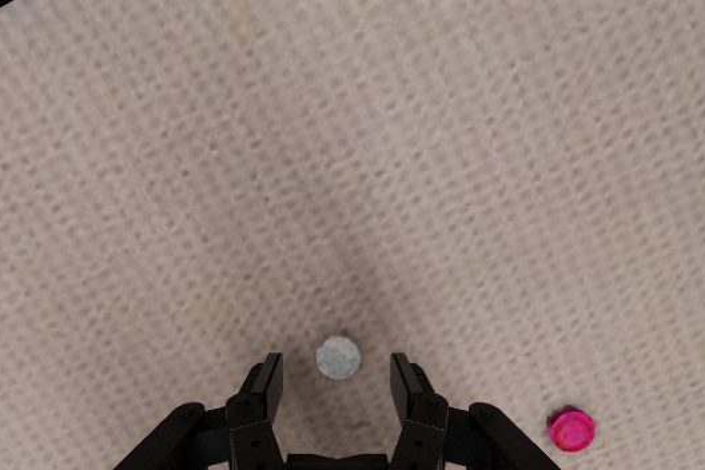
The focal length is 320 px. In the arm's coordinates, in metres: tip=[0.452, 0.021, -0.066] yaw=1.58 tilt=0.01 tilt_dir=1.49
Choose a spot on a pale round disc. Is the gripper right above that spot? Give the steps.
Pale round disc: at (345, 359)
Spot straight below the gripper: (336, 344)
Offset right in the picture ≈ 0.006 m
Offset up in the picture ≈ -0.010 m
Picture right, in the arm's axes = (cos(yaw), sin(yaw)) = (cos(1.58), sin(1.58)) = (-0.009, 1.000)
Picture up, in the arm's axes = (-sin(yaw), cos(yaw)) = (-1.000, -0.009)
Move = offset right * picture right + offset up * picture up = 0.006 * (-0.009, 1.000) + (-0.010) * (-1.000, -0.009) = (0.010, 0.006) m
Target = tip + move = (0.452, 0.021) + (0.010, 0.006) = (0.462, 0.027) m
Distance to move = sqrt(0.010^2 + 0.006^2) = 0.012 m
Lined up (within 0.02 m)? 0.012 < 0.02, so yes
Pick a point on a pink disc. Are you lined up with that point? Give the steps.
Pink disc: at (573, 433)
Spot straight below the gripper: (336, 344)
Offset right in the picture ≈ 0.153 m
Offset up in the picture ≈ -0.059 m
Picture right, in the arm's axes = (cos(yaw), sin(yaw)) = (cos(1.58), sin(1.58)) = (-0.009, 1.000)
Picture up, in the arm's axes = (-sin(yaw), cos(yaw)) = (-1.000, -0.009)
Move = offset right * picture right + offset up * picture up = 0.153 * (-0.009, 1.000) + (-0.059) * (-1.000, -0.009) = (0.058, 0.154) m
Target = tip + move = (0.452, 0.021) + (0.058, 0.154) = (0.510, 0.175) m
Distance to move = sqrt(0.058^2 + 0.154^2) = 0.165 m
Lined up (within 0.02 m)? 0.165 >= 0.02, so no
